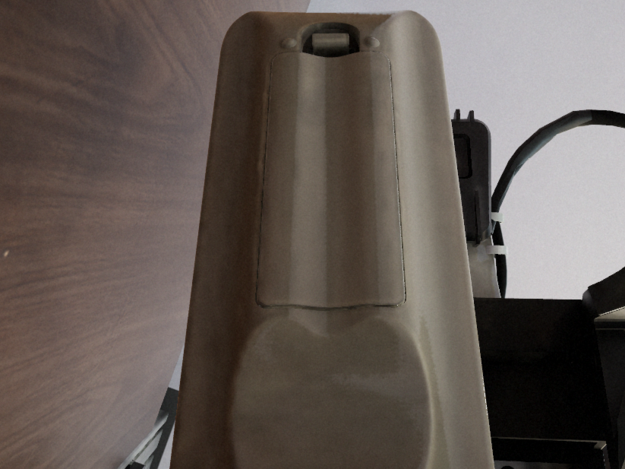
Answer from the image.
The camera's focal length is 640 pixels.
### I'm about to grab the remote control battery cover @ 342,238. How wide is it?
roughly 0.02 m

